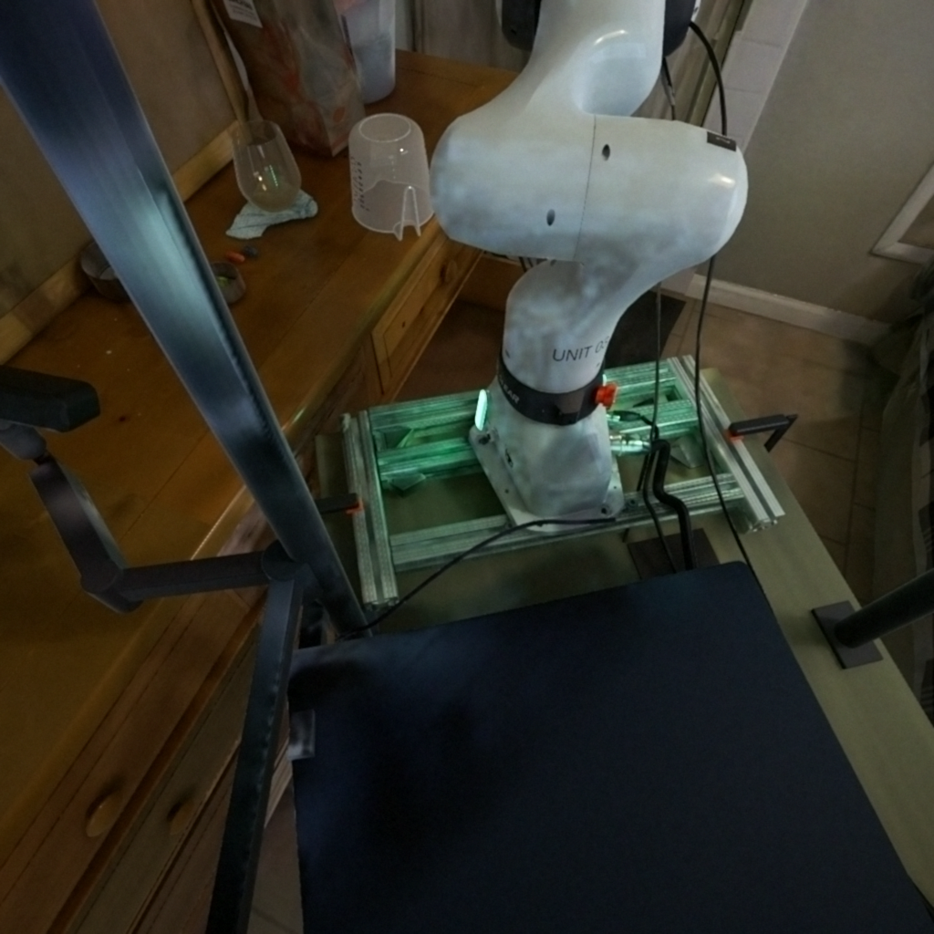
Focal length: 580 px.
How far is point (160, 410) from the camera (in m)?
0.705
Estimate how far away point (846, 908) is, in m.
0.383
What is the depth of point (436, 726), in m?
0.439
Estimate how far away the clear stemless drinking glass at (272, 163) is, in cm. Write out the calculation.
Actual size ≈ 8.6 cm
Opposite edges: (236, 176), (292, 157)
Size in pixels = √((292 − 236)² + (176 − 157)²) = 59 px
Distance from the camera = focal length × actual size ÷ size in pixels = 580 × 8.6 ÷ 59 = 84.5 cm
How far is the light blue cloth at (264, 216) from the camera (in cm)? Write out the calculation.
Actual size ≈ 13.0 cm
Opposite edges: (233, 223), (317, 205)
Size in pixels = √((317 − 233)² + (223 − 205)²) = 86 px
Distance from the camera = focal length × actual size ÷ size in pixels = 580 × 13.0 ÷ 86 = 87.7 cm
